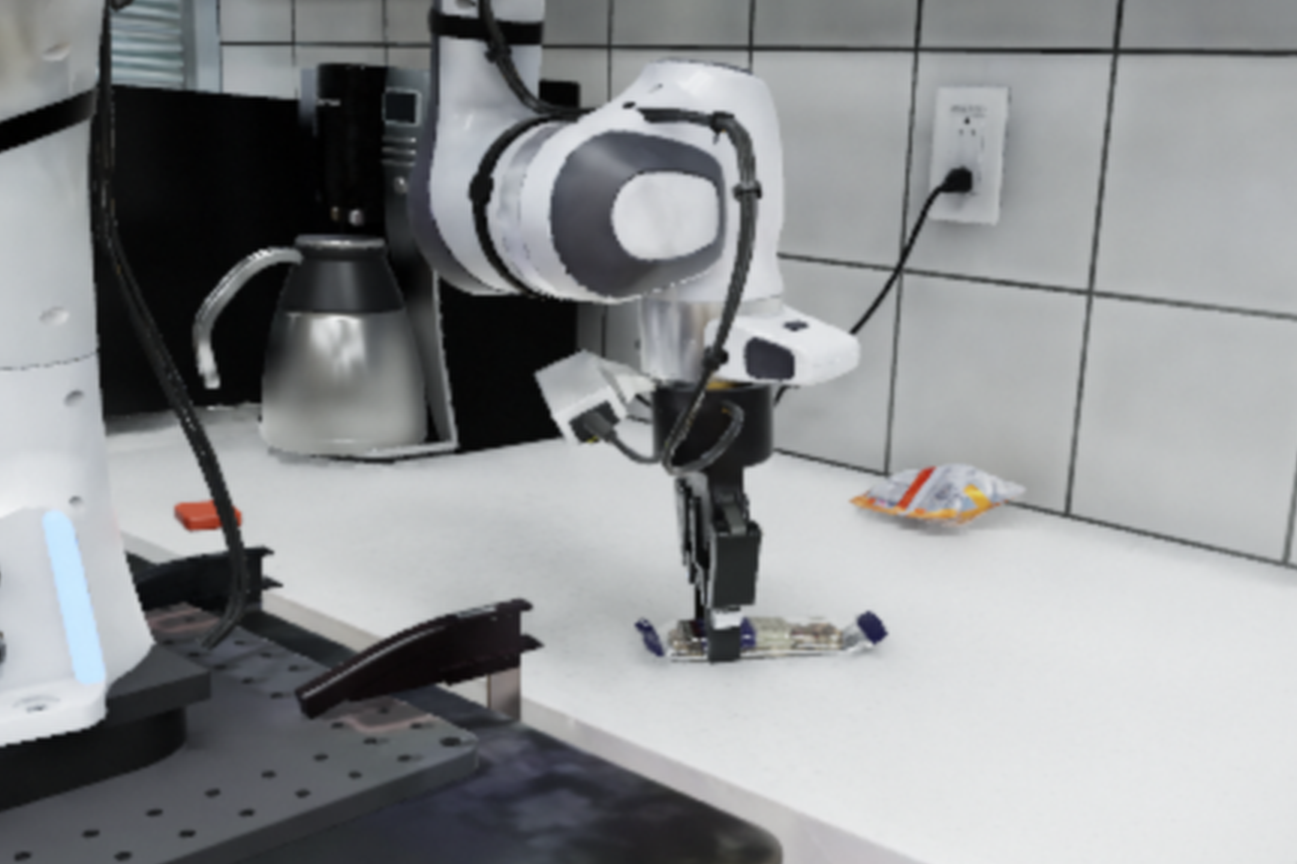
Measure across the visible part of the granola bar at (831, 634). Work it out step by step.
Real span ~ 9.8 cm
Edges: (740, 639), (887, 632)
Span in pixels = sqrt((887 - 740)**2 + (639 - 632)**2) = 147 px
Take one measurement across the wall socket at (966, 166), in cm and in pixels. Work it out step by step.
Real span ~ 12.1 cm
Edges: (962, 222), (974, 84)
Span in pixels = sqrt((974 - 962)**2 + (222 - 84)**2) = 139 px
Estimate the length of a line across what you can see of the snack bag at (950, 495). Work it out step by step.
Real span ~ 14.0 cm
Edges: (860, 495), (1016, 495)
Span in pixels = 1016 - 860 = 156 px
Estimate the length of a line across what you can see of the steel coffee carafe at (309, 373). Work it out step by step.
Real span ~ 19.0 cm
Edges: (294, 250), (319, 454)
Span in pixels = sqrt((319 - 294)**2 + (454 - 250)**2) = 206 px
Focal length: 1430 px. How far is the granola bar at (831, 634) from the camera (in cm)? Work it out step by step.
Distance from the camera = focal length * real span / span in pixels = 1430 * 9.8 / 147 = 95.3 cm
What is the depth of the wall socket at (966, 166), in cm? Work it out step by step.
Distance from the camera = focal length * real span / span in pixels = 1430 * 12.1 / 139 = 124.5 cm
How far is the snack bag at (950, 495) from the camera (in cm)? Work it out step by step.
Distance from the camera = focal length * real span / span in pixels = 1430 * 14.0 / 156 = 128.3 cm
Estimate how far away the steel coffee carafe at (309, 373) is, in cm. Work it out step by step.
Distance from the camera = focal length * real span / span in pixels = 1430 * 19.0 / 206 = 131.9 cm
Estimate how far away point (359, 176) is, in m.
1.345
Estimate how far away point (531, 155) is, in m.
0.747
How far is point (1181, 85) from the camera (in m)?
1.166
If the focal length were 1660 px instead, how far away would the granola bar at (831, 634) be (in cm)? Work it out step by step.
Distance from the camera = focal length * real span / span in pixels = 1660 * 9.8 / 147 = 110.7 cm
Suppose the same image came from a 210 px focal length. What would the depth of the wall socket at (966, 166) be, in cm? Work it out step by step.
Distance from the camera = focal length * real span / span in pixels = 210 * 12.1 / 139 = 18.3 cm
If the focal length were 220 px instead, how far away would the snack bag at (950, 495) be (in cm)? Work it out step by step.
Distance from the camera = focal length * real span / span in pixels = 220 * 14.0 / 156 = 19.7 cm
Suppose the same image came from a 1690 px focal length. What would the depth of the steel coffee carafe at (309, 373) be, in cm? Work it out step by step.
Distance from the camera = focal length * real span / span in pixels = 1690 * 19.0 / 206 = 155.9 cm
